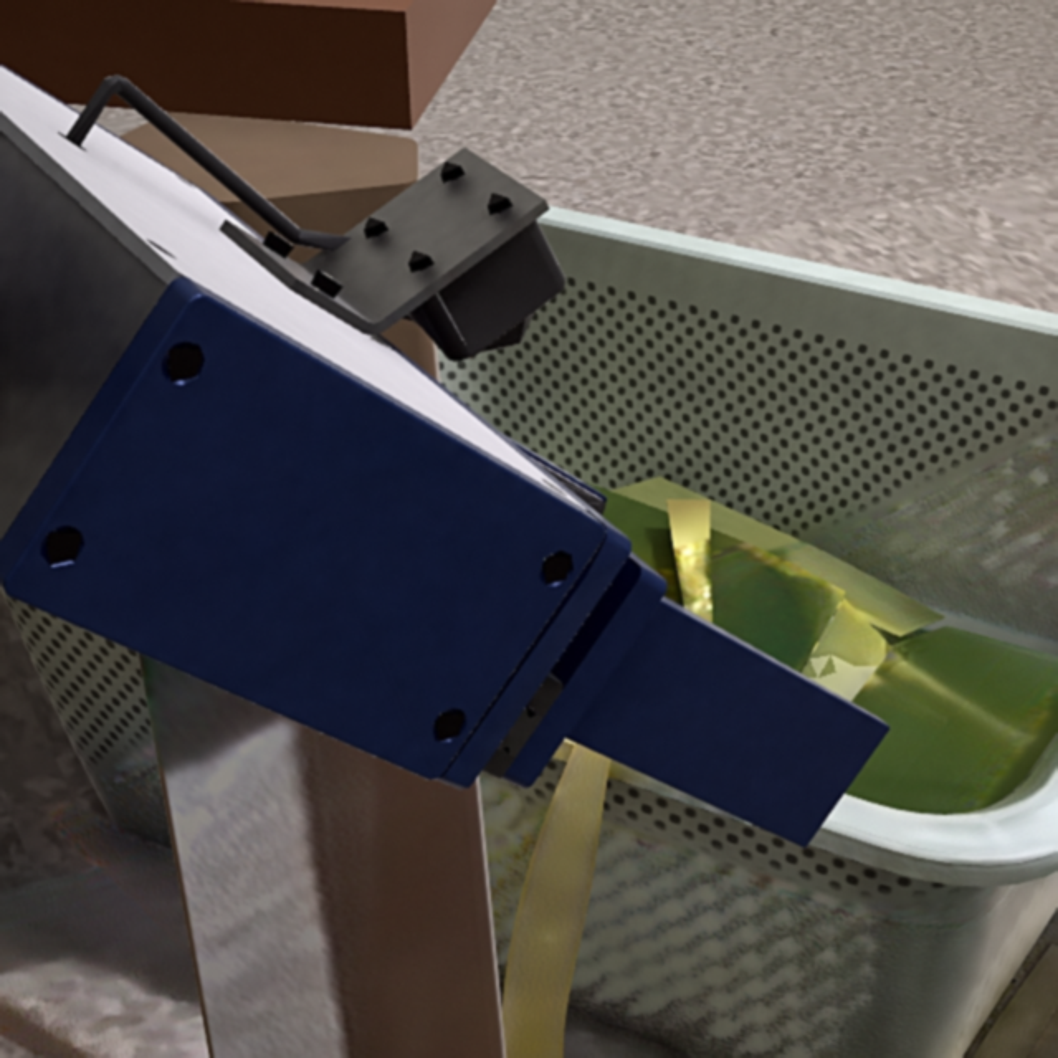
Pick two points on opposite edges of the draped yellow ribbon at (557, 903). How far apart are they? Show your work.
Real span ≈ 2.1 cm
Endpoints: (521, 897), (586, 908)
Span in the image = √((586 - 521)² + (908 - 897)²) = 66 px
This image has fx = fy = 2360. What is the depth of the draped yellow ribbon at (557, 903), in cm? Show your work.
Depth = focal length · real span / span in the image = 2360 · 2.1 / 66 = 75.1 cm
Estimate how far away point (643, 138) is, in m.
1.649
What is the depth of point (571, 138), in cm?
165.3
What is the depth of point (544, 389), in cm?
116.1
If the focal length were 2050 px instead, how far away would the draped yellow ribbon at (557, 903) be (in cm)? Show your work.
Depth = focal length · real span / span in the image = 2050 · 2.1 / 66 = 65.2 cm
